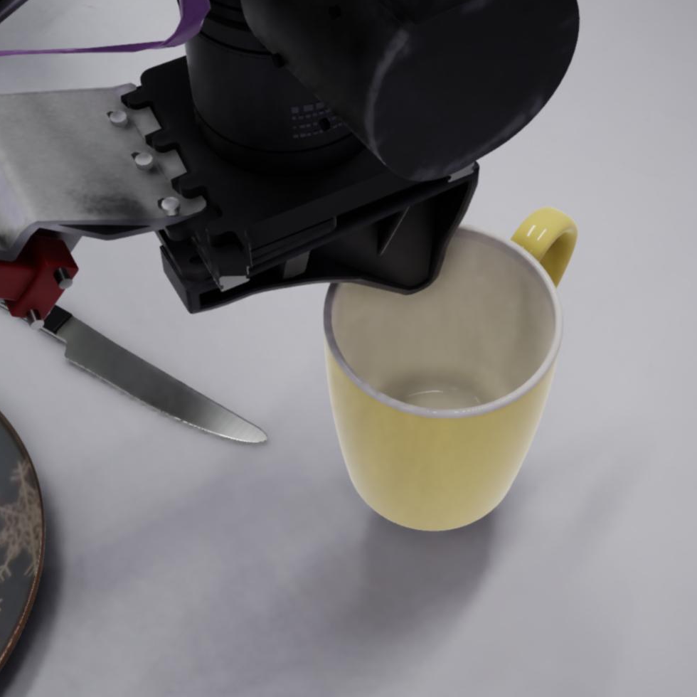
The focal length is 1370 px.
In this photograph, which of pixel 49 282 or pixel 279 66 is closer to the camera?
pixel 279 66

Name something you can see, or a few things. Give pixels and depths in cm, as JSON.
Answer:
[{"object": "yellow mug", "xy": [407, 379], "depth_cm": 55.8}, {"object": "knife", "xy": [76, 333], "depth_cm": 63.1}]

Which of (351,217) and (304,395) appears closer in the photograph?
(351,217)

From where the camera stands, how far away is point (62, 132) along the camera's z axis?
0.40m

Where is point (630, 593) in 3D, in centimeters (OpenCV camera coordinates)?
(11.3, 9.8, 54.9)

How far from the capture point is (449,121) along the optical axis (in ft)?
1.01

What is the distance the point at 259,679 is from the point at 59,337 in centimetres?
19.3

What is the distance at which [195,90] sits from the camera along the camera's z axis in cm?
39.2

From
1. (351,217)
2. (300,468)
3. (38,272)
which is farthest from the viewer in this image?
(300,468)

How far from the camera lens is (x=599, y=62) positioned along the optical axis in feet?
2.41

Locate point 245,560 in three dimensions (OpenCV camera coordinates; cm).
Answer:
(-4.2, 8.7, 56.4)

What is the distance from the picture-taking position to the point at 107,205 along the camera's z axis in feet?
1.27

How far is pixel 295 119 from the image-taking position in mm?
380

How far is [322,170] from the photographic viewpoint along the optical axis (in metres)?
0.40

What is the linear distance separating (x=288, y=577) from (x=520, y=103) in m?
0.29

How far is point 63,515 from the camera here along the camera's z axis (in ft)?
1.90

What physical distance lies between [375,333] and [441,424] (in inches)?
3.42

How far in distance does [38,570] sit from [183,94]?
0.22 metres
